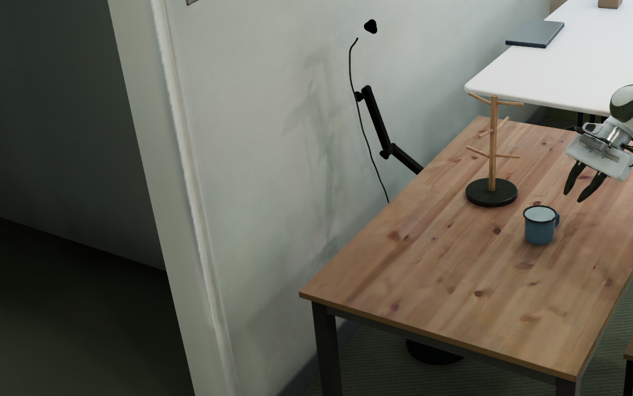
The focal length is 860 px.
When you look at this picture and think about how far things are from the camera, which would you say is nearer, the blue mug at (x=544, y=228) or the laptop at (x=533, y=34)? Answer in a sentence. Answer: The blue mug is the nearer one.
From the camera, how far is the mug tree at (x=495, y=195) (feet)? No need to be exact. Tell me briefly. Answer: Around 8 feet.
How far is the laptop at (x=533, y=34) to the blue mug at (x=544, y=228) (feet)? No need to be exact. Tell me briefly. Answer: Looks like 5 feet.
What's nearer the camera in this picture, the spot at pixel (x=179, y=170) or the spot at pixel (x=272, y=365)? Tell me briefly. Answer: The spot at pixel (x=179, y=170).
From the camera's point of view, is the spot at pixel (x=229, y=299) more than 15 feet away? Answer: No.
